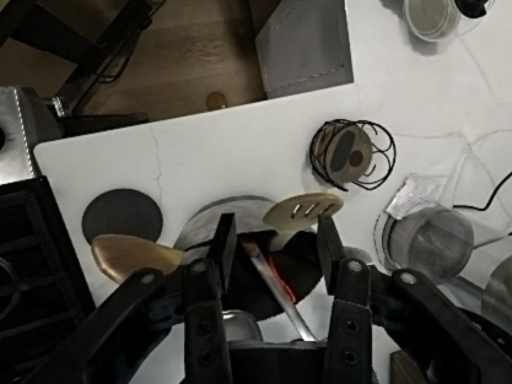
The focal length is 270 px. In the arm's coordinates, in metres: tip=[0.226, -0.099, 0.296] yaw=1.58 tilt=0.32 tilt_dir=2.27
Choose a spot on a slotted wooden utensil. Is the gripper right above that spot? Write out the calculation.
Slotted wooden utensil: at (292, 225)
Spot straight below the gripper: (229, 153)
Error right in the image ≈ 0.040 m
Error up in the image ≈ -0.041 m
Image right, in the arm's axes = (cos(yaw), sin(yaw)) = (cos(1.58), sin(1.58)) = (-0.009, 1.000)
Image up, in the arm's axes = (-sin(yaw), cos(yaw)) = (-1.000, -0.009)
Move = error right * image right + error up * image up = 0.040 * (-0.009, 1.000) + (-0.041) * (-1.000, -0.009) = (0.041, 0.040) m
Target = tip + move = (0.226, -0.099) + (0.041, 0.040) = (0.267, -0.059) m
Length of the move = sqrt(0.041^2 + 0.040^2) = 0.057 m
Lined up (within 0.02 m)? 0.057 >= 0.02, so no
